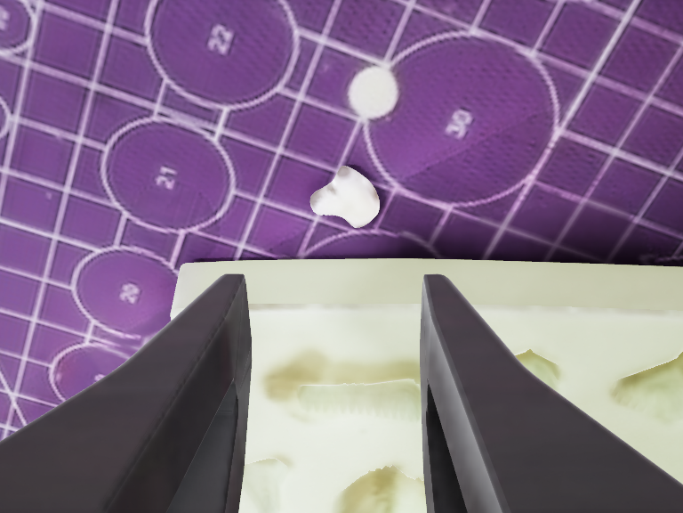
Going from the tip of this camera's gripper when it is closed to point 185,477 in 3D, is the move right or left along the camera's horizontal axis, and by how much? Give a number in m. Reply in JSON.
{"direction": "left", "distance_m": 0.018}

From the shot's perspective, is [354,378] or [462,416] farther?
[354,378]

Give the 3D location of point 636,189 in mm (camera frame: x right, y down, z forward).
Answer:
(49, -11, 154)

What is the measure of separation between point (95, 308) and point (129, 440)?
101mm

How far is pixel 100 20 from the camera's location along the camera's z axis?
0.461 feet

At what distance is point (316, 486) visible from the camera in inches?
6.94

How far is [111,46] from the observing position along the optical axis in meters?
0.143

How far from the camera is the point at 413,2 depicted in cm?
13.7

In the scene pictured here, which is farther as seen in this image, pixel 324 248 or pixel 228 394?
pixel 324 248

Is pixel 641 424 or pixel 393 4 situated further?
pixel 641 424

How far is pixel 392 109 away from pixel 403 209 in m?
0.019

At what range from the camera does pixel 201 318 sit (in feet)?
0.343

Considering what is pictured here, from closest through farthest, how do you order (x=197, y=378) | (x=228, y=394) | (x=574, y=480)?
(x=574, y=480), (x=197, y=378), (x=228, y=394)

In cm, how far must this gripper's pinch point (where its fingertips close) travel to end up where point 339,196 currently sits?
3.2

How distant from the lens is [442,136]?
5.90 inches

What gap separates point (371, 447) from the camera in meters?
0.170

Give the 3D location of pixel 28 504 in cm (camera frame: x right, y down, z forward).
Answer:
(-2.2, 1.7, 6.6)

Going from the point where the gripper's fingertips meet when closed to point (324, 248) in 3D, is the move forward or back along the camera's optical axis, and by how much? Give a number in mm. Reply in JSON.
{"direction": "forward", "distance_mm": 37}

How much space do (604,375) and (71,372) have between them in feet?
0.327

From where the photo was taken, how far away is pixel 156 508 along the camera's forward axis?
0.079 m

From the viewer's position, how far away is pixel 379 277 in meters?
0.157

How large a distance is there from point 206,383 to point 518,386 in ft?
0.106

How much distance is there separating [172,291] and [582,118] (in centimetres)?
7.7

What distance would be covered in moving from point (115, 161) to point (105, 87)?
0.043 ft

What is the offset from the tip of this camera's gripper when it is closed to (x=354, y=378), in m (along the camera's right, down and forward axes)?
(0.003, 0.013, 0.033)

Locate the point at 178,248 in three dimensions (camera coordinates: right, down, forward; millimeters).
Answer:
(-28, -1, 164)

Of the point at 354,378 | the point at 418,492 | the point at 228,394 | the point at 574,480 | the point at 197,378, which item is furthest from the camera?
the point at 418,492
